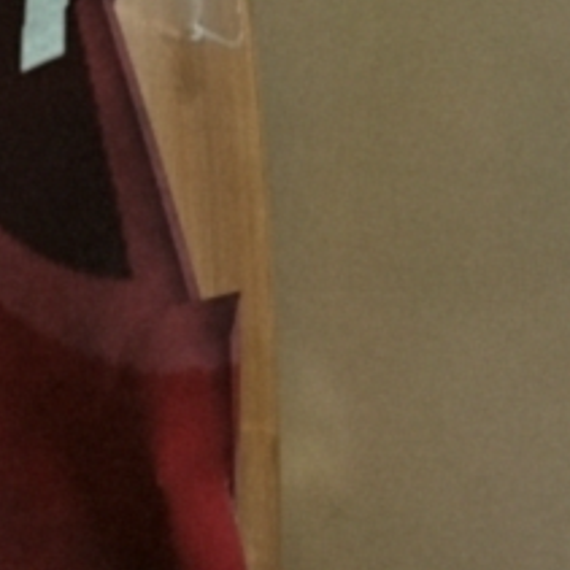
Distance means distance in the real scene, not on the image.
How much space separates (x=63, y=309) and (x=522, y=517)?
0.49 m

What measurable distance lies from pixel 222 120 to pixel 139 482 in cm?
48.3

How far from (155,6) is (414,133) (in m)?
0.24

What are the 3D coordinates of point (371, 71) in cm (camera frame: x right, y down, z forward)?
(8.5, -19.7, 55.8)

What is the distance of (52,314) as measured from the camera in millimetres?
108

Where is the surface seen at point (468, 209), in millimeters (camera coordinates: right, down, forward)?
(158, -65, 519)

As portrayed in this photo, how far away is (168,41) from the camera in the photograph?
47.3cm

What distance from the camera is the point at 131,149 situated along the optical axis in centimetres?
10.9

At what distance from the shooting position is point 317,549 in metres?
0.57

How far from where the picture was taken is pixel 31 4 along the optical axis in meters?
0.12

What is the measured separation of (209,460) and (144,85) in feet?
1.33

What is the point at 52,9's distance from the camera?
4.76 inches

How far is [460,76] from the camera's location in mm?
520

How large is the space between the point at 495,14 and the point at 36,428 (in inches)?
20.99

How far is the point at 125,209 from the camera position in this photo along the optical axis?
107 mm

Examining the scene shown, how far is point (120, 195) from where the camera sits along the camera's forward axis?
0.354 feet

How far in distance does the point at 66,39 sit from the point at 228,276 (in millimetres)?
408

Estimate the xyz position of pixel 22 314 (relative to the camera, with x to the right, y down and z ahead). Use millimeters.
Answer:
(-50, 5, 112)
